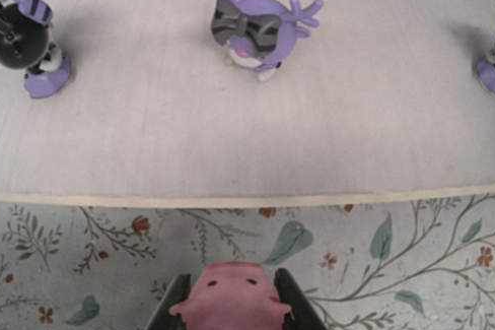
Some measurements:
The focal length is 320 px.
how much to nudge the hand left or right for the purple plastic toy seen at (260, 44)
[cm] Round it.
=> Right 1 centimetre
The purple plastic toy seen at (260, 44) — how far ahead of the fingertips along the approach axis?
[a] 6 centimetres [b] 3 centimetres
=> [a] 6 centimetres
Is moving up or moving down in the wrist cam view what aims the gripper at the purple plastic toy seen at (260, 44)?
[a] up [b] down
=> [a] up
